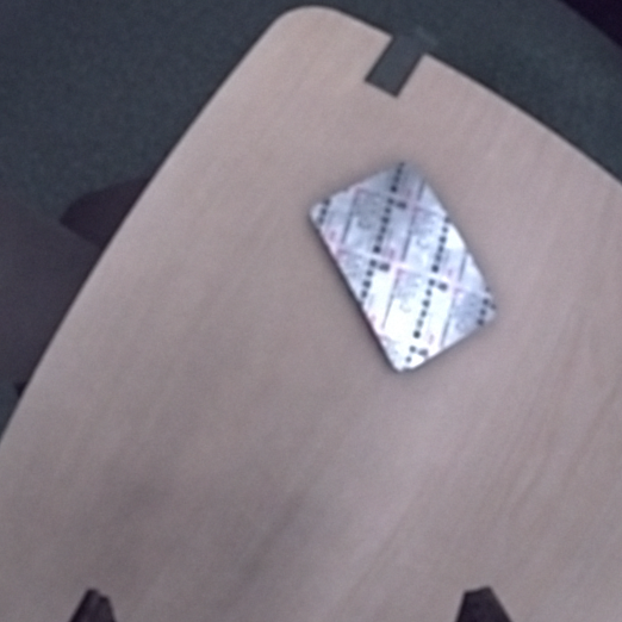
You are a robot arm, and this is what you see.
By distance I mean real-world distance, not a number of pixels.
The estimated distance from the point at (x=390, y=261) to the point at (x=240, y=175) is 3.3 inches.
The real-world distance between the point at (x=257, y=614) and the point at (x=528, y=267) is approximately 8.6 inches.
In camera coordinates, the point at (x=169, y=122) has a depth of 35.2 inches.
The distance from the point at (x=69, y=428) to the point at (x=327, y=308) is 5.5 inches.
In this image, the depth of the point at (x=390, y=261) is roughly 8.3 inches.
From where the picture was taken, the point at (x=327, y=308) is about 8.5 inches away.
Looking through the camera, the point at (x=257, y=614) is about 7.8 inches away.
